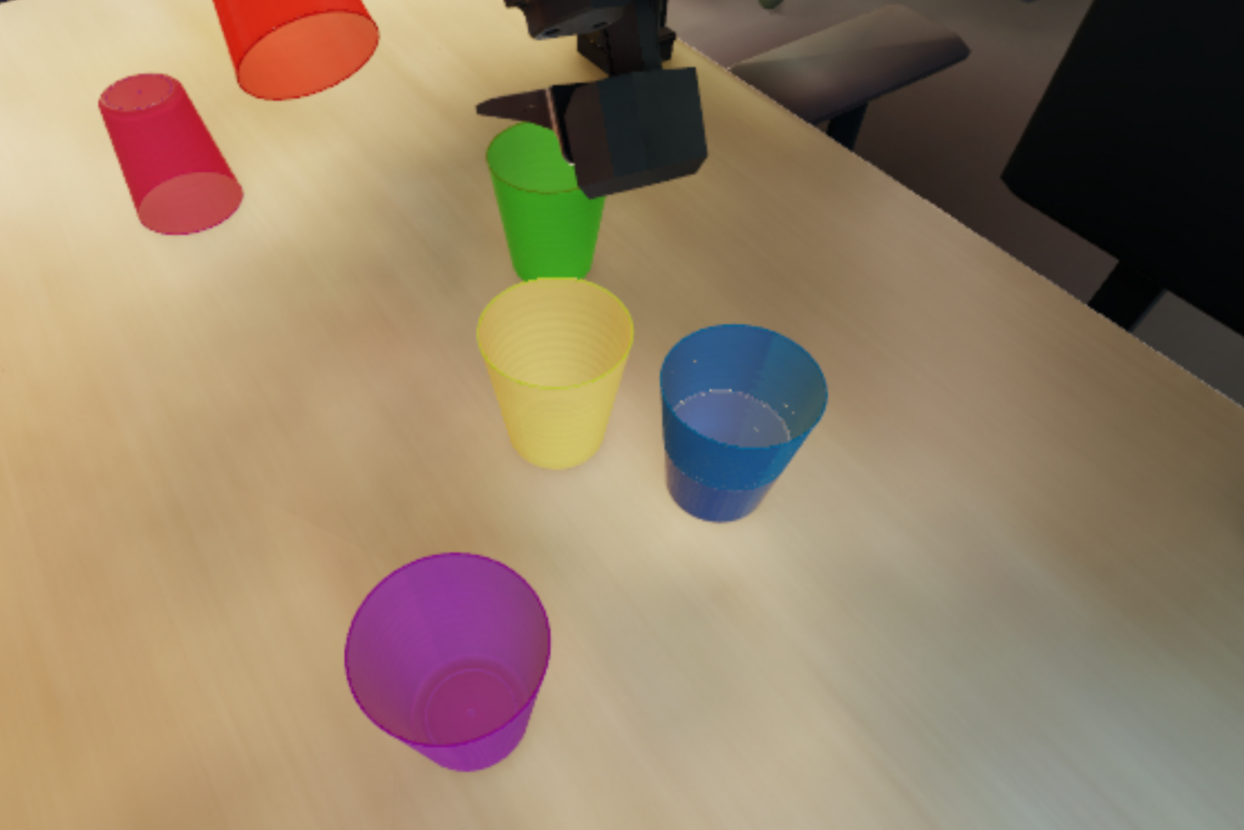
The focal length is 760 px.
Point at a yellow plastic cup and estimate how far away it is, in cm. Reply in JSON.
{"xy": [549, 390], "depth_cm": 35.4}
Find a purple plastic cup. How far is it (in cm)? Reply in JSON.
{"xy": [457, 656], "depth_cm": 36.4}
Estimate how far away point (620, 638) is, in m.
0.372
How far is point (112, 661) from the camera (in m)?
0.369
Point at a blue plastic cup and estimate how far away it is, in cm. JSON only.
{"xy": [732, 401], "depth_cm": 40.0}
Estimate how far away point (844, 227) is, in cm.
54.2
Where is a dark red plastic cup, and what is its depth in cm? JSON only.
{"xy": [157, 153], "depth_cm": 50.4}
